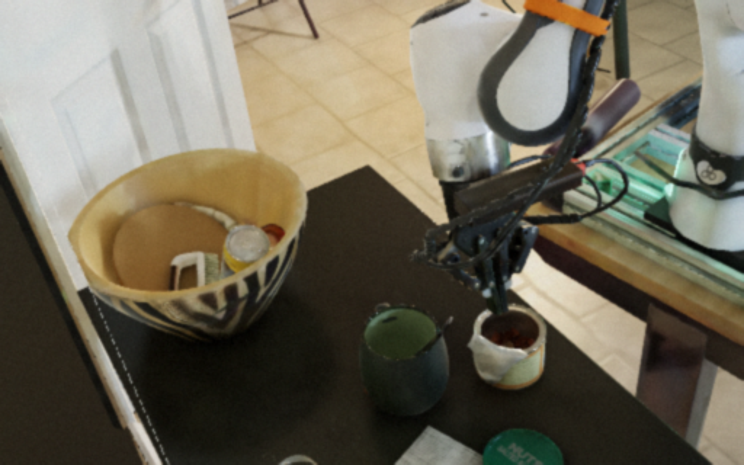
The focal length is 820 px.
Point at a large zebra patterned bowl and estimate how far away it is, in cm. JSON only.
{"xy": [227, 172], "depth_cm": 118.3}
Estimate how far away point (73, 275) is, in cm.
168.2
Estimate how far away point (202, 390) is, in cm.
103.7
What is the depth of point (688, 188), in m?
1.088
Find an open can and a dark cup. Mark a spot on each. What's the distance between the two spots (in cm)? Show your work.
Open can: at (490, 365), depth ~ 95.9 cm
Dark cup: at (381, 358), depth ~ 90.0 cm
Offset across the image ~ 12.9 cm
Depth offset = 95.9 - 90.0 = 5.9 cm
Distance = sqrt(offset across the image**2 + depth offset**2) = sqrt(12.9**2 + 5.9**2) = 14.2 cm
